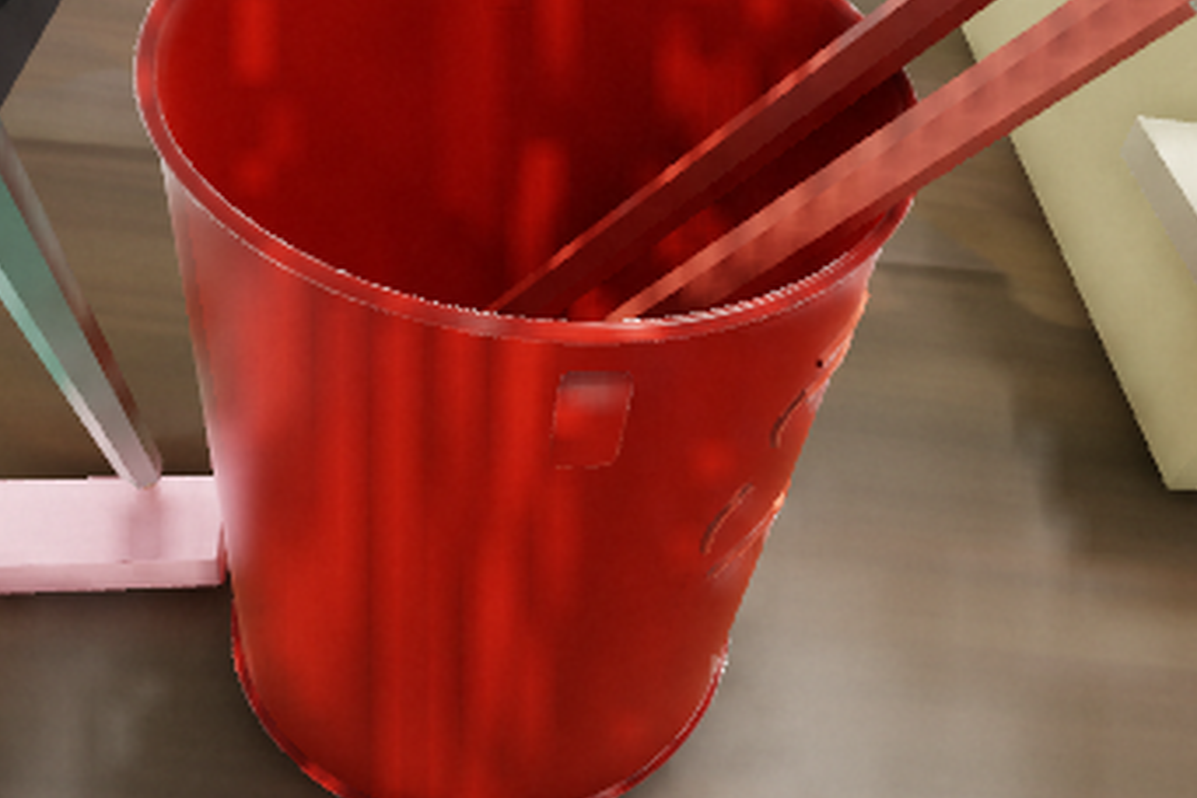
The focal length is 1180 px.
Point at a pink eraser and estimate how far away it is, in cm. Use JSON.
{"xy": [152, 554], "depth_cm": 22.4}
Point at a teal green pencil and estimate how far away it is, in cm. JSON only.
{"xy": [40, 267], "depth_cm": 12.3}
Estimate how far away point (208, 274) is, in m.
0.136
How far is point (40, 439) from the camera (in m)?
0.248
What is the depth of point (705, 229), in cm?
21.2
